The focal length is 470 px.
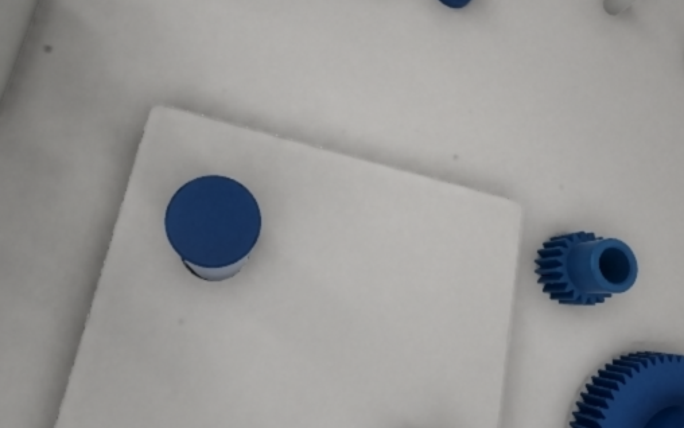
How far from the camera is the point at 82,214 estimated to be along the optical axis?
118 mm

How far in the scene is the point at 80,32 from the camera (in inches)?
4.98

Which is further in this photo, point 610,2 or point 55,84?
point 610,2

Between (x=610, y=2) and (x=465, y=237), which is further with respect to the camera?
(x=610, y=2)

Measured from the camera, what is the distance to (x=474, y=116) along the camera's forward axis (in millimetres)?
154

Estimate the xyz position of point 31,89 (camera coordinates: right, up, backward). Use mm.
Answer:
(-83, 33, -121)

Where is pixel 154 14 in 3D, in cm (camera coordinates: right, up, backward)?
(-5.4, 5.8, -13.3)

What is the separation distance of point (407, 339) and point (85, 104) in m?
0.106

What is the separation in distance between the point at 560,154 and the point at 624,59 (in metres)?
0.048

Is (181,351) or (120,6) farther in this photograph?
(120,6)

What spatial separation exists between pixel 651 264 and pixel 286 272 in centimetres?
12.7

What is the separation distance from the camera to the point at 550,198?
15.6 centimetres

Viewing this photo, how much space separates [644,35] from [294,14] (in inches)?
5.19

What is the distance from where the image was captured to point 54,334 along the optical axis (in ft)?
0.366

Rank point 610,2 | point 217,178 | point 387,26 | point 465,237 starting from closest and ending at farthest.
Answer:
point 217,178 < point 465,237 < point 387,26 < point 610,2

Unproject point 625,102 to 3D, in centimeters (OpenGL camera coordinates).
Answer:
(10.1, 3.9, -17.1)

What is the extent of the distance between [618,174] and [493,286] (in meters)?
0.072

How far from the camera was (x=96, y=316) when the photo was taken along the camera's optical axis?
0.103 metres

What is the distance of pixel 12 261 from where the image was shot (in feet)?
0.368

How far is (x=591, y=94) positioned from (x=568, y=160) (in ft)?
0.090

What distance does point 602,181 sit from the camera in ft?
0.533

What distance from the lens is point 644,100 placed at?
0.569 ft

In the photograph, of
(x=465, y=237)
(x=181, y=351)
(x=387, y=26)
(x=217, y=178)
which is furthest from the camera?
(x=387, y=26)
